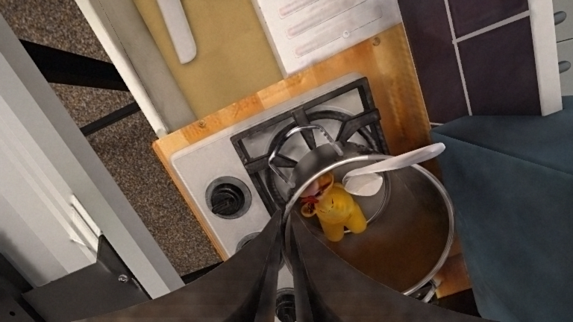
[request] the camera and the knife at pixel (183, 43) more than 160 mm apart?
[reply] yes
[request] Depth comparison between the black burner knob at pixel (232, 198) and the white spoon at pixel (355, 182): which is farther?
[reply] the black burner knob
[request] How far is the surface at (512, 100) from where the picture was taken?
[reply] 12.2 cm
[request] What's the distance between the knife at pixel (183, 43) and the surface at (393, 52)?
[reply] 26.4 cm
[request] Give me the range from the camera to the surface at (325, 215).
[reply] 14.2 cm
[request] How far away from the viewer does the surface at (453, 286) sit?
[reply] 25.6 cm
